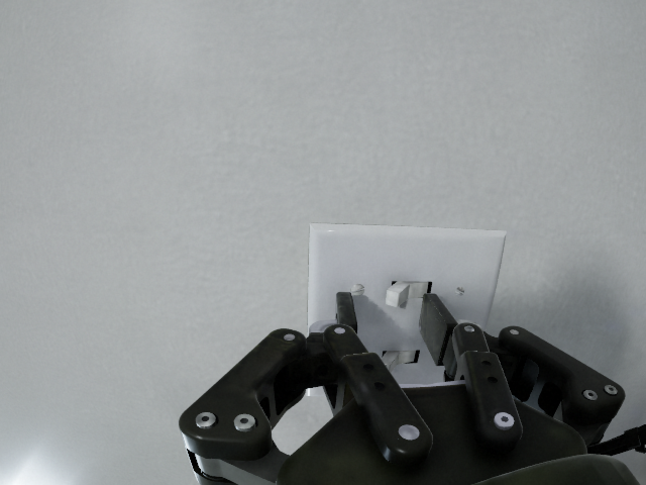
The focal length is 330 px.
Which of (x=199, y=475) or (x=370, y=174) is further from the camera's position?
(x=370, y=174)

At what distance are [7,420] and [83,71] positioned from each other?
1.396 feet

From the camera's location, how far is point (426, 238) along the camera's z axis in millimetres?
169

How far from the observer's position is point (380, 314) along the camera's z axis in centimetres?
18.1

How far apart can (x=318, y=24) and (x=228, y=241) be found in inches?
4.91

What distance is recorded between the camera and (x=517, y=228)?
17.3 centimetres

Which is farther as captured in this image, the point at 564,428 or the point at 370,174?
the point at 370,174

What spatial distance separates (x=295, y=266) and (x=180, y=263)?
2.63 inches

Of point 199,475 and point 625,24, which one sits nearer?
point 199,475

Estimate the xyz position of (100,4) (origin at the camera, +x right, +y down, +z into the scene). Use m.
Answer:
(-0.137, -0.146, 0.132)

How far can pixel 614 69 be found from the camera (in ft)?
0.466

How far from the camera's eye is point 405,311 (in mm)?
180

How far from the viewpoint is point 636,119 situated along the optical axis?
15.1 cm

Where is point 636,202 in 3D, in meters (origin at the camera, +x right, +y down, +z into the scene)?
(0.237, -0.030, 0.167)

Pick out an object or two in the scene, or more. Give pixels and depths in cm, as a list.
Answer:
- light switch (393, 356): 18.3 cm

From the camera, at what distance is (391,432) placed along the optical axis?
6.4 cm

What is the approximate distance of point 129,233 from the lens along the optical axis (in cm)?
17.2

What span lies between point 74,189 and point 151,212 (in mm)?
61
